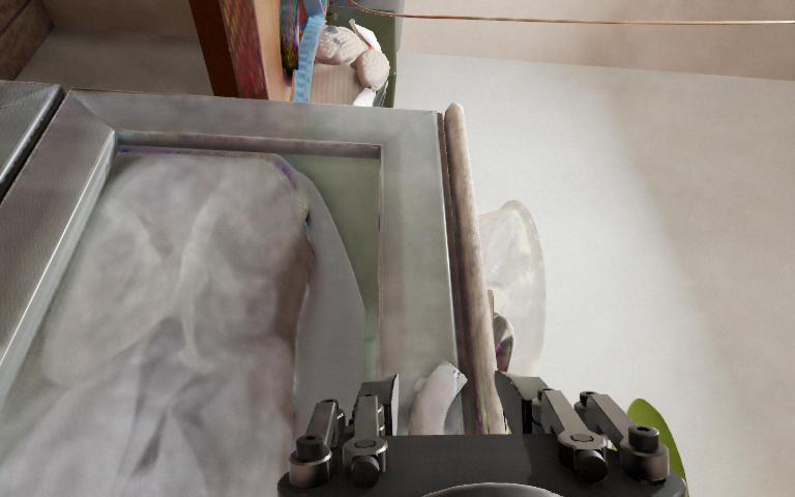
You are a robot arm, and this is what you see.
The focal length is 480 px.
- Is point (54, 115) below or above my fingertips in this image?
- above
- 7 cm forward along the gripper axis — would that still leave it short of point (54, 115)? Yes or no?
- yes
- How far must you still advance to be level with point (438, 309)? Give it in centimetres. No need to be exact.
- 10 cm
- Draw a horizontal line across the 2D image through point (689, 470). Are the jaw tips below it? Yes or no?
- no
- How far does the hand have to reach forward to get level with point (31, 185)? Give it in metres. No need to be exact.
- 0.12 m
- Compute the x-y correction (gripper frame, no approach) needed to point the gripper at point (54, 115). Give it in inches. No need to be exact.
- 12 in to the left; 7 in up
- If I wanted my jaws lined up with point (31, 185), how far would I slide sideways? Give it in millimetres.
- 298 mm to the left
